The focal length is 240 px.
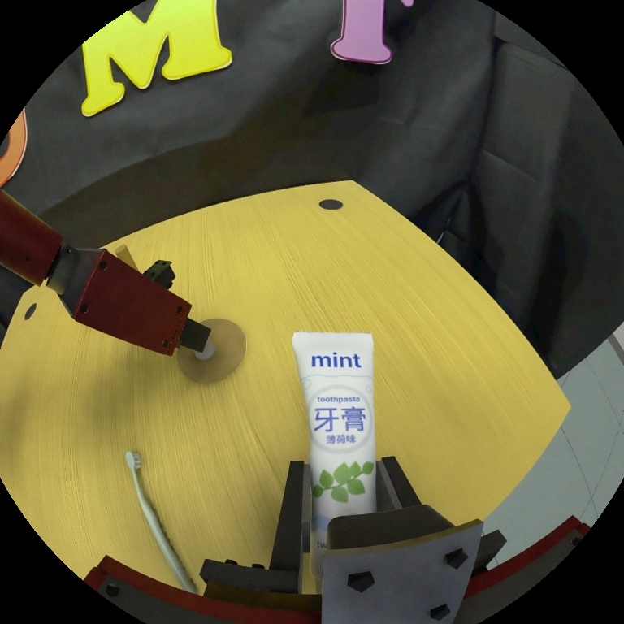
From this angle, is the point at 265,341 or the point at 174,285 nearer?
the point at 265,341

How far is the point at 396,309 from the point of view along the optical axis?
13.58 inches

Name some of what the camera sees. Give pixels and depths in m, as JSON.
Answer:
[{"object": "round brown coaster", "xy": [227, 337], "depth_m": 0.309}, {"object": "light green toothbrush", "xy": [132, 460], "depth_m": 0.185}]

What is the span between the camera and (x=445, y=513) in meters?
0.168

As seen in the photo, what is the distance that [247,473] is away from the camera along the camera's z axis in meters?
0.206

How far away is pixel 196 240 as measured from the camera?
464mm

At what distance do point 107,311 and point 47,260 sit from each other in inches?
2.75

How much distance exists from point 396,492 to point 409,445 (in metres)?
0.180

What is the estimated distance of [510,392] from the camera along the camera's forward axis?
0.250 meters

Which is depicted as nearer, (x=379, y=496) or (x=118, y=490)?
(x=379, y=496)

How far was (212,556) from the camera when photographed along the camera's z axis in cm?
14.1

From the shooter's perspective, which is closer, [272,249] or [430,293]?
[430,293]

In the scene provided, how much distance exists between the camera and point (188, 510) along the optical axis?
0.562ft

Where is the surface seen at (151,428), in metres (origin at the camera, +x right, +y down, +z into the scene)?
(-0.194, 0.141, 0.226)

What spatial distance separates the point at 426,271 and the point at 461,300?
8.2 centimetres

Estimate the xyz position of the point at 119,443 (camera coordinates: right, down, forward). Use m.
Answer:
(-0.242, 0.165, 0.206)

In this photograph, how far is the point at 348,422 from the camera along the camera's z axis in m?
0.108

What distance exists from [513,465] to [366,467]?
27.4 centimetres
